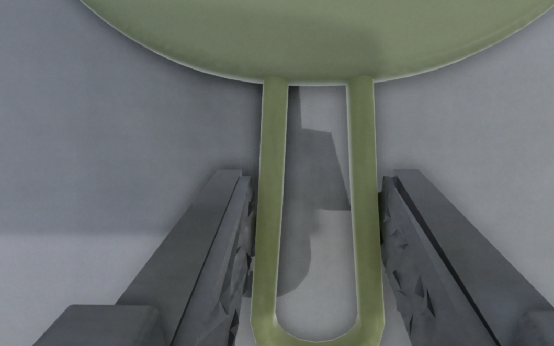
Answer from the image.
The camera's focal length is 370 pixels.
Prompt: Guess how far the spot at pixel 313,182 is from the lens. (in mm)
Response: 83 millimeters.

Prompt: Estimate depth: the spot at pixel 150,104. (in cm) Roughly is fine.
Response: 8 centimeters.

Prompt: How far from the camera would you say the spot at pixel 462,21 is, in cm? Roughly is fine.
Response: 6 centimeters.

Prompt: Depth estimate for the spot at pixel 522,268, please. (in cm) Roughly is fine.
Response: 8 centimeters.

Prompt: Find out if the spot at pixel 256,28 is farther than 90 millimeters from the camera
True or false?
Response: False.

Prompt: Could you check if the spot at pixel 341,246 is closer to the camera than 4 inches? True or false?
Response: True.

